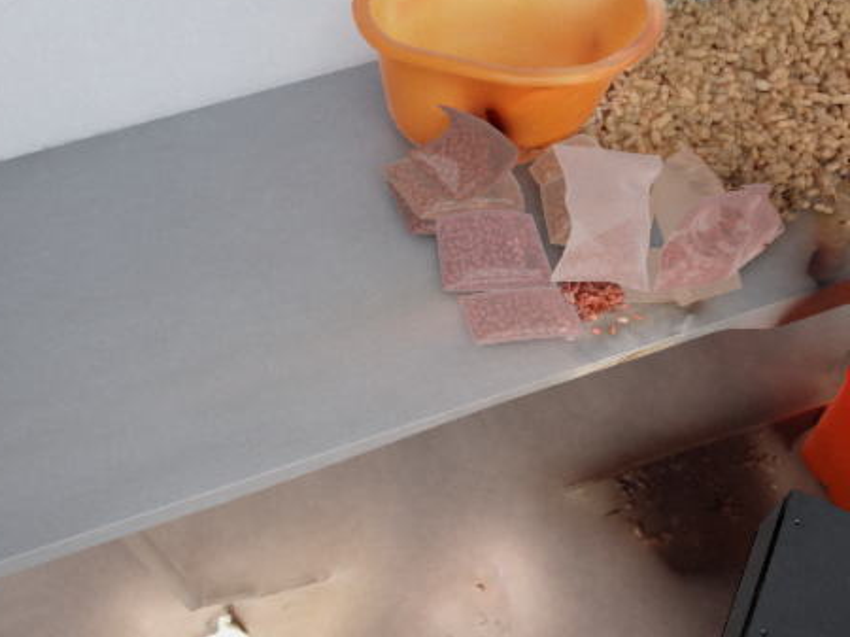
Input: How wide must the gripper open to fit around the kernel bag near (520, 263)?
A) 12.8 inches
B) 2.7 inches
C) 5.9 inches
Output: C
